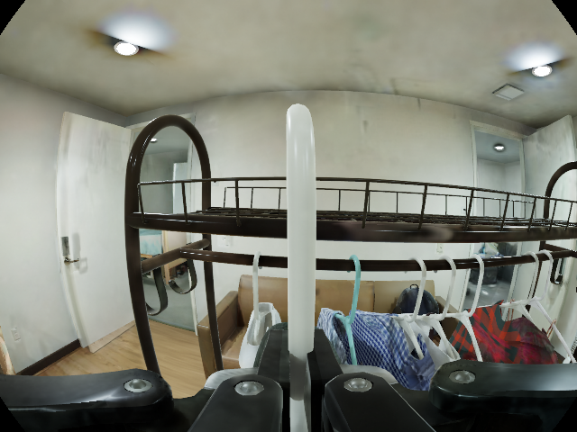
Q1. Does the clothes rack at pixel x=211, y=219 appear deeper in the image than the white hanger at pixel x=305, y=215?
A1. Yes.

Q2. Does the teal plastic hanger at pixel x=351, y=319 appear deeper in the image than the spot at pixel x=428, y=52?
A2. No.

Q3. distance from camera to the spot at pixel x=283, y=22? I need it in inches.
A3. It's about 39.9 in away.

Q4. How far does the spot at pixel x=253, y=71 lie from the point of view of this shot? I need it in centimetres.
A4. I'd estimate 161.1 cm.

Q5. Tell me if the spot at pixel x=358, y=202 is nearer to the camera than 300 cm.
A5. Yes.

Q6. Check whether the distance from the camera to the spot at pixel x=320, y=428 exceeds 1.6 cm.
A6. Yes.

